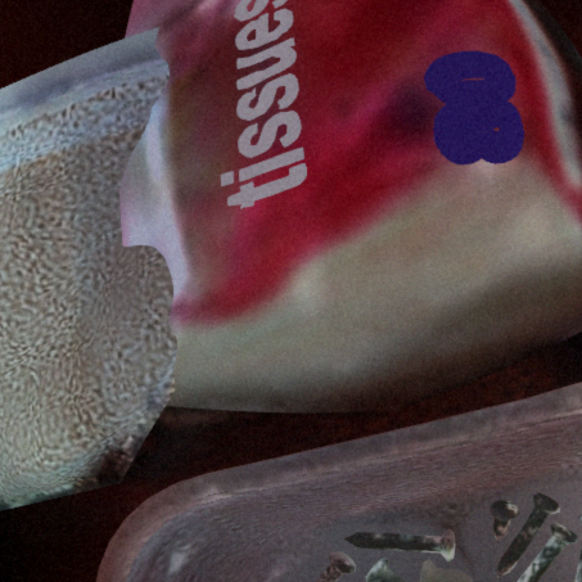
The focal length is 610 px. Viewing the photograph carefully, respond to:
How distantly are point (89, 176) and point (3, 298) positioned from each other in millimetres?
32

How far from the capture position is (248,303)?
0.366 ft

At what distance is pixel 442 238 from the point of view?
88 millimetres

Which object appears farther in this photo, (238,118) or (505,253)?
(238,118)

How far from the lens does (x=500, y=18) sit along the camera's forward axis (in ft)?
0.329

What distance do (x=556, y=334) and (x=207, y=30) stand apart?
0.321ft

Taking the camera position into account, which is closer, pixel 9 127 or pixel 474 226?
pixel 474 226

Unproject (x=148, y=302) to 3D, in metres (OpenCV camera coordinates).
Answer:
(-0.030, 0.002, 0.125)

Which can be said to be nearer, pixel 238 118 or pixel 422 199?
pixel 422 199

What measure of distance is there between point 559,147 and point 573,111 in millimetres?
12

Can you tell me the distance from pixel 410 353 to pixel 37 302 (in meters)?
0.080

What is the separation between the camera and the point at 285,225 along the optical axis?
0.102 metres

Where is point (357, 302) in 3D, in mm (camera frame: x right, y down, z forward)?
(11, 2, 98)

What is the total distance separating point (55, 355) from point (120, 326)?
21 millimetres

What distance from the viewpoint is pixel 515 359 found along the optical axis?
0.340 ft

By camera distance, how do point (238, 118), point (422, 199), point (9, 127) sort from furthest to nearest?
point (9, 127) > point (238, 118) > point (422, 199)

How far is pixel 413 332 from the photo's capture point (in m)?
0.100

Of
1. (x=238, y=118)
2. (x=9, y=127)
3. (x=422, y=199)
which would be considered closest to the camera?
(x=422, y=199)

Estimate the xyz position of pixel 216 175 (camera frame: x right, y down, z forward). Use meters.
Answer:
(-0.015, -0.022, 0.116)

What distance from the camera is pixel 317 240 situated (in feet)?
0.319

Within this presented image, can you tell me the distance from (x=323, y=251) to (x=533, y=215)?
3.4 centimetres

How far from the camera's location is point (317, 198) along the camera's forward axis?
9.6 centimetres

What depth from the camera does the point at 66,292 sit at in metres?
0.130
